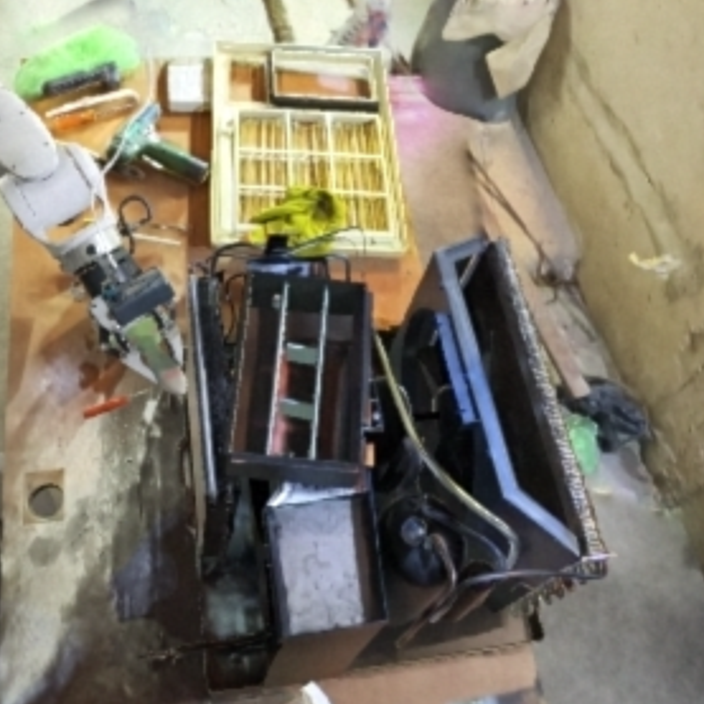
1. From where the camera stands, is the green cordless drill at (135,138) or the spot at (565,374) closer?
green cordless drill at (135,138)
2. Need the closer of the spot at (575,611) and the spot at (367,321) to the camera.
spot at (367,321)
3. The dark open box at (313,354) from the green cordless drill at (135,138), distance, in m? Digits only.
0.80
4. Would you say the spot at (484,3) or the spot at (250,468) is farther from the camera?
spot at (484,3)
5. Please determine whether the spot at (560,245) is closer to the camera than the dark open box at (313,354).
no
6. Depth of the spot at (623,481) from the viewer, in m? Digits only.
2.39
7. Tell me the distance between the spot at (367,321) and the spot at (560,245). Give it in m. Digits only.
1.78
